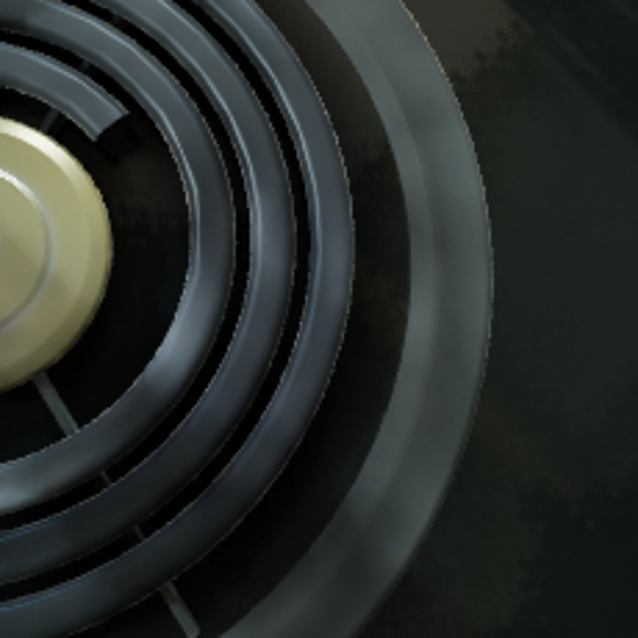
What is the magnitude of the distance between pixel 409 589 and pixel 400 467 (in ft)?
0.07

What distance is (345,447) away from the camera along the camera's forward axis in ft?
0.58

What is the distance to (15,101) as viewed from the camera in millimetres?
182

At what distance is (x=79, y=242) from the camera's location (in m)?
0.17

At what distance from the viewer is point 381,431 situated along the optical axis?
17.9cm

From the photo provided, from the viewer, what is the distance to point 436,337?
17.9 centimetres

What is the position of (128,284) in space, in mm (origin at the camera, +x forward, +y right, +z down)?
(180, -33, -7)

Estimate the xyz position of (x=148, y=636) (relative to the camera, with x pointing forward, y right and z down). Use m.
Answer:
(0.174, -0.027, 0.051)

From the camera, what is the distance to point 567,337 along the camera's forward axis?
0.18m

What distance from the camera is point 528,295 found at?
18.2cm

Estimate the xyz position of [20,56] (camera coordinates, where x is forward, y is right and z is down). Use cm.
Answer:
(17.2, -5.1, -4.5)

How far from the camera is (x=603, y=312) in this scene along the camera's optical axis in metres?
0.18

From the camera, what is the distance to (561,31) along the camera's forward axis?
18.6 cm
